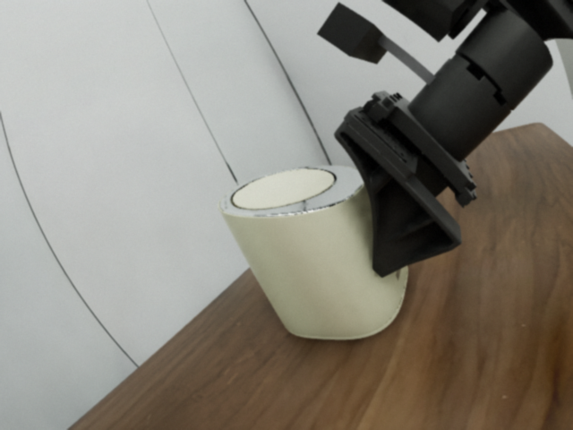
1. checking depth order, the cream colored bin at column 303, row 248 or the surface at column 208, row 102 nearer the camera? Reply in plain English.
Should be the cream colored bin at column 303, row 248.
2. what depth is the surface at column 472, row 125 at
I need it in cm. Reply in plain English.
Around 12.9 cm.
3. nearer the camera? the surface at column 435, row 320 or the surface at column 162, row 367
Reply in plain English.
That's the surface at column 435, row 320.
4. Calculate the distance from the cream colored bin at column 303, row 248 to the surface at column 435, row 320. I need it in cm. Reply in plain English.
Roughly 13.0 cm.
